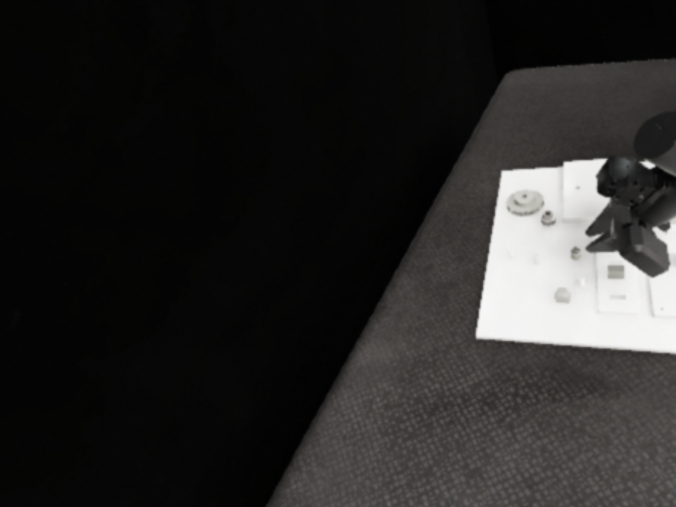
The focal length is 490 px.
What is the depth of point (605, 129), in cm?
96.6
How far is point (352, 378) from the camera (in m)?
0.740
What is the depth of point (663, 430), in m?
0.559
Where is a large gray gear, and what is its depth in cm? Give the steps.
Position in the image: (535, 202)
Edge pixels: (505, 203), (543, 203)
Apparent span = 543 - 505 = 38 px
Physical span ~ 6.4 cm
Distance from the camera = focal length * physical span / apparent span = 490 * 6.4 / 38 = 82.5 cm
